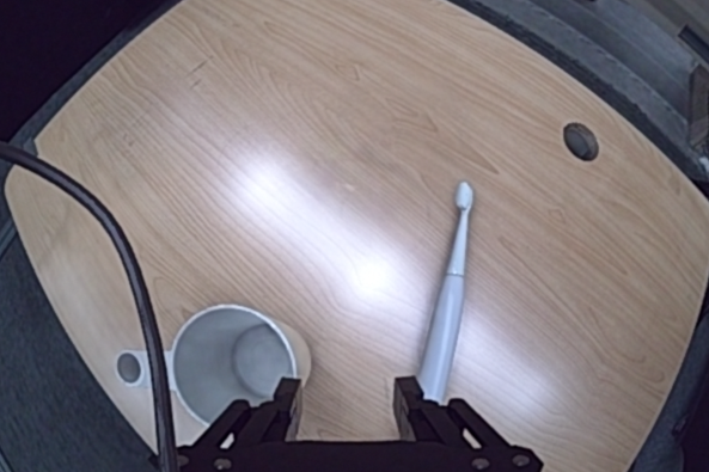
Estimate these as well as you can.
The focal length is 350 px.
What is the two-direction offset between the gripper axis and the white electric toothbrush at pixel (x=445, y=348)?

0.073 m to the right and 0.021 m down

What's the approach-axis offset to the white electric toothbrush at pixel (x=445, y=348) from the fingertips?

0.108 m

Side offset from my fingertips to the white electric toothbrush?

0.073 m to the right

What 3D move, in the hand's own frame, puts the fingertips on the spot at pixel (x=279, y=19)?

0.082 m to the left, 0.323 m up and 0.241 m forward

